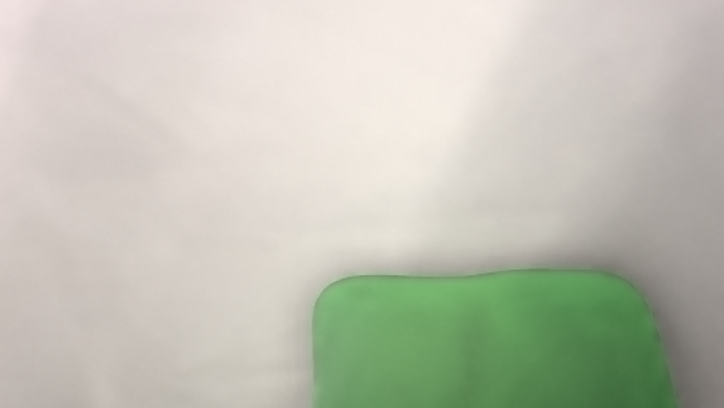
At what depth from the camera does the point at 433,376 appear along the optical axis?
11.1cm

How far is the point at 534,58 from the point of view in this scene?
14.6 centimetres

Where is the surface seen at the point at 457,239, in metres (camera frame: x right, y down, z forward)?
(0.026, 0.010, 0.145)

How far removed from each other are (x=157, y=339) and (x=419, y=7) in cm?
11.3

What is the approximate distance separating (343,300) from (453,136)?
5.2 centimetres

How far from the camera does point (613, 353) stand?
0.11m

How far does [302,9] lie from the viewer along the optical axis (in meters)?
0.16

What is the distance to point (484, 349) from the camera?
114mm

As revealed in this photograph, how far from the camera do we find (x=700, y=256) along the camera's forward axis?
136 mm

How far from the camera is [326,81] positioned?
0.15m

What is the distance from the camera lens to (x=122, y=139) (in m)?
0.16

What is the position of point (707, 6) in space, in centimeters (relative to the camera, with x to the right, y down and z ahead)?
(9.2, -5.2, 14.1)

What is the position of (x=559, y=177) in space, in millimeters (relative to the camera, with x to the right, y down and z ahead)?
(53, -7, 143)

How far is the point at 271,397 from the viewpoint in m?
0.15
